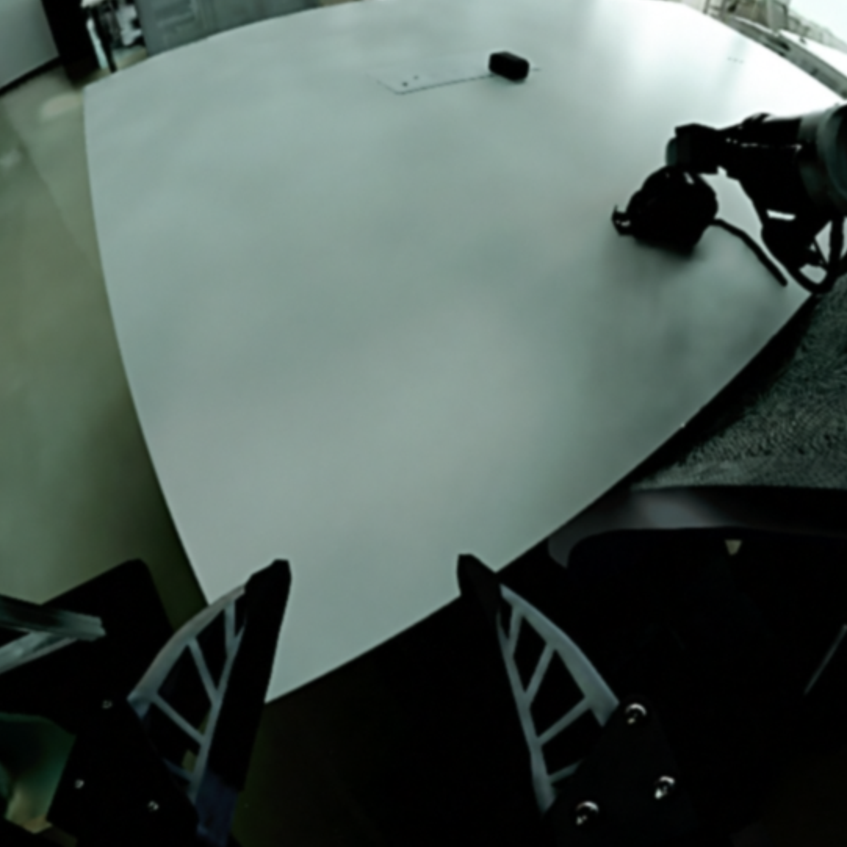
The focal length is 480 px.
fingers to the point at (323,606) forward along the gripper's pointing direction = 3.9 inches
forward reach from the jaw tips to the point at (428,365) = 9.5 inches
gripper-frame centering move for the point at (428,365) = Right 1.3 inches and down 0.9 inches
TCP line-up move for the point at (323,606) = Left 1.5 inches and down 5.1 inches
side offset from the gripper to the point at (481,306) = Right 3.1 inches
